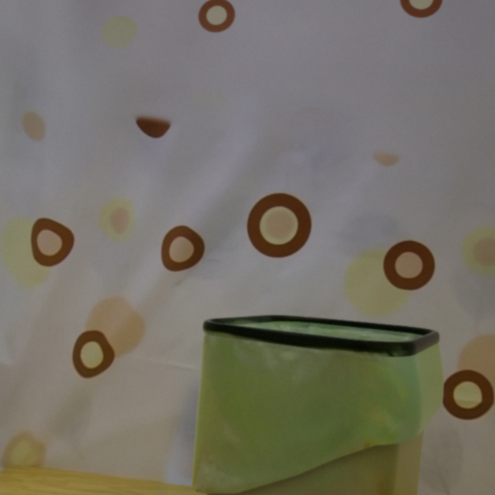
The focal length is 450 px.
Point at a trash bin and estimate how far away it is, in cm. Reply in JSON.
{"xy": [333, 427], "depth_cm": 39.7}
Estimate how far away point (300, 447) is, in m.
0.413
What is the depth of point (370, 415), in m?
0.381
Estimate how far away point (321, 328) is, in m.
0.618
